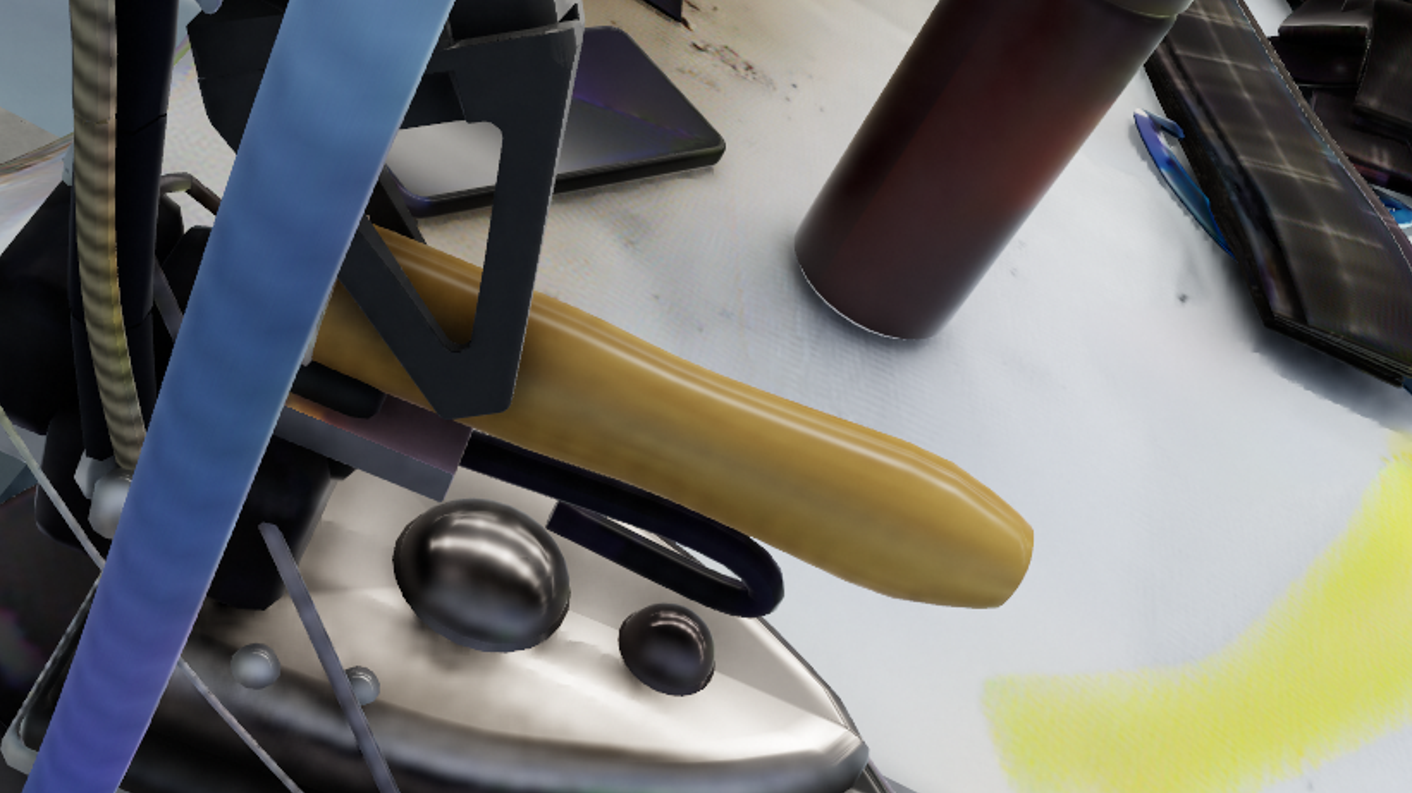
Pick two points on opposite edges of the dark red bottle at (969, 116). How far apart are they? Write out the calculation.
Physical span ~ 6.8 cm
Opposite edges: (899, 64), (1055, 181)
Apparent span = sqrt((1055 - 899)**2 + (181 - 64)**2) = 195 px
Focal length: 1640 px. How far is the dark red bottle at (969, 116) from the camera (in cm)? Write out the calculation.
Distance = focal length * physical span / apparent span = 1640 * 6.8 / 195 = 57.2 cm
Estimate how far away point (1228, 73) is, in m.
0.872
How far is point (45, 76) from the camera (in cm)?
168.0
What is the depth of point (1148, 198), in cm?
79.1
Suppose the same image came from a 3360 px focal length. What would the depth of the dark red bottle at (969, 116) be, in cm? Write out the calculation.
Distance = focal length * physical span / apparent span = 3360 * 6.8 / 195 = 117.2 cm
